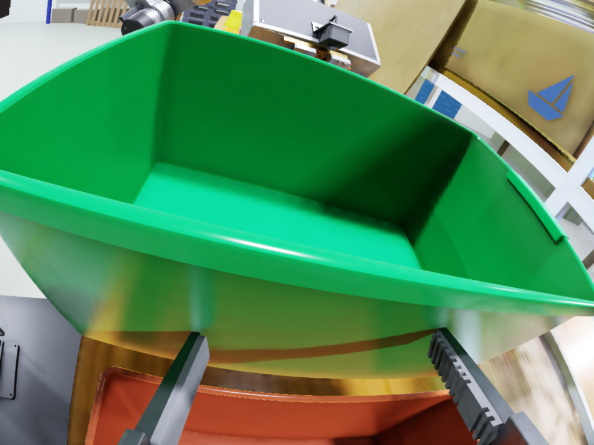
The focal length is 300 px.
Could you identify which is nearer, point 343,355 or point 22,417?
point 343,355

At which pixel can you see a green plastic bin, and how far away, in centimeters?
(301, 209), 30.1 centimeters

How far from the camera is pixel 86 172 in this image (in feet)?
0.452

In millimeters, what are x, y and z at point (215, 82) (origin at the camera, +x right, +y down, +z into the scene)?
(-69, -119, 234)

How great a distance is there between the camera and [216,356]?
0.463 ft

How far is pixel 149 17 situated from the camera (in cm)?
39.1

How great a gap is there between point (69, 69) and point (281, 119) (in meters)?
0.188

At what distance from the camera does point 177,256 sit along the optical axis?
0.061 meters

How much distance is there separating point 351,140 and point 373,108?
0.038 metres

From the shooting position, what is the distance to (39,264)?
80 mm

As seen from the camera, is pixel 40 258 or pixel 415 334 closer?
pixel 40 258

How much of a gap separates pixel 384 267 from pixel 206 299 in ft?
0.180

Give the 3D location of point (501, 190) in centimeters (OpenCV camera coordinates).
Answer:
(19.0, -3.0, 23.9)

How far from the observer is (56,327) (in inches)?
26.09

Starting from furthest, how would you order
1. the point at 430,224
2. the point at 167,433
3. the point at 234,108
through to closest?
the point at 430,224
the point at 234,108
the point at 167,433

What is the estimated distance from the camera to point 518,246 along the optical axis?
0.678 feet

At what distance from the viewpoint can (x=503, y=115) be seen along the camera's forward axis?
0.378 m

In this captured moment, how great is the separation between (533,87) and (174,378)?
19.83 inches
